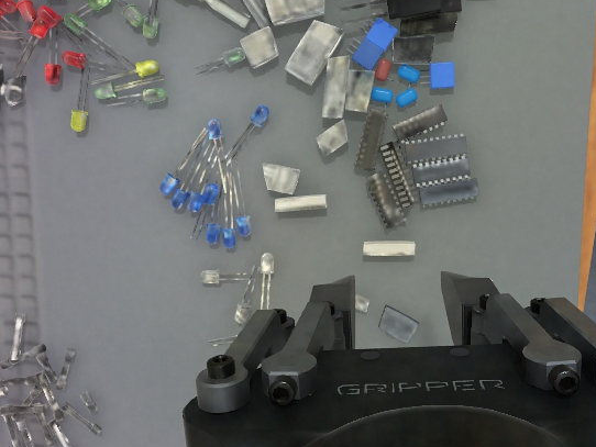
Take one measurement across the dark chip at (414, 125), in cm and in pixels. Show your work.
Actual span ≈ 2.2 cm
Endpoints: (395, 134), (444, 112)
Span in the image = √((444 - 395)² + (134 - 112)²) = 54 px
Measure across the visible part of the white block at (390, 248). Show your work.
Actual span ≈ 2.2 cm
Endpoints: (362, 248), (414, 248)
Span in the image = 414 - 362 = 52 px
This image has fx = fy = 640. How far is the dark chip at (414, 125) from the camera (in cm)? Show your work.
Depth = focal length × actual span / span in the image = 640 × 2.2 / 54 = 26.1 cm
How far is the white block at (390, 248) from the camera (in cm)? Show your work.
Depth = focal length × actual span / span in the image = 640 × 2.2 / 52 = 27.1 cm
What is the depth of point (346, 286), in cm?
20.1
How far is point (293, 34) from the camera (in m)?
0.27
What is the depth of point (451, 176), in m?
0.27
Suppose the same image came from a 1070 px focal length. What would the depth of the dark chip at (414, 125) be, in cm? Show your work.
Depth = focal length × actual span / span in the image = 1070 × 2.2 / 54 = 43.6 cm
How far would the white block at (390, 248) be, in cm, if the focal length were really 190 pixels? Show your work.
Depth = focal length × actual span / span in the image = 190 × 2.2 / 52 = 8.0 cm
